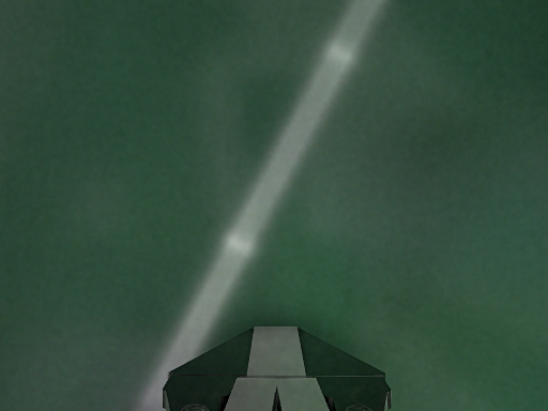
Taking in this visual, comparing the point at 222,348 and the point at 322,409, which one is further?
the point at 222,348

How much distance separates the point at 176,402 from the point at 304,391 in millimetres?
23

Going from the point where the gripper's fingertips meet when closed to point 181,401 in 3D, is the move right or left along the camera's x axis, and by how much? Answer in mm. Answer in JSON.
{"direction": "left", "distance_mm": 17}

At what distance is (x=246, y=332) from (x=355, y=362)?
0.035 meters

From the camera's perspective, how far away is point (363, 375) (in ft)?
0.309

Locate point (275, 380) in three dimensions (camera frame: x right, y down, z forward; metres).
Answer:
(0.000, 0.034, 0.090)

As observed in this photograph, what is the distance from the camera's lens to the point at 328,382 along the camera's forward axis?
91mm

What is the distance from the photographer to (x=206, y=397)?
8.4cm

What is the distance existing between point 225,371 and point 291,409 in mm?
23

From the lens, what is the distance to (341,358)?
10.4cm

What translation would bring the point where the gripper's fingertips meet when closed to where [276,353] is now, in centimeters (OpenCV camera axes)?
(0.0, -1.3, -2.2)

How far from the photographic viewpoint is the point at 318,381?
0.091m

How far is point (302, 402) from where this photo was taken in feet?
0.263

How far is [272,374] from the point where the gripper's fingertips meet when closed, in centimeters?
3.7

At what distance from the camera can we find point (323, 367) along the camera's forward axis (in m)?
0.099

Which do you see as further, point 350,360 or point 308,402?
point 350,360

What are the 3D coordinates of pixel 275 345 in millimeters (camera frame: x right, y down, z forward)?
(0, 34, 112)

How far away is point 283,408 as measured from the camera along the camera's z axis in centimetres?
7.8

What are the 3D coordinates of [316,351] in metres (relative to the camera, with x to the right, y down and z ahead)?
(0.010, 0.035, 0.109)

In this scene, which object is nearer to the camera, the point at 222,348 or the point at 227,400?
the point at 227,400

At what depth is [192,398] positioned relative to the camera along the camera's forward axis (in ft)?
0.273

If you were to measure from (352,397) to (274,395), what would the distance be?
0.014 metres
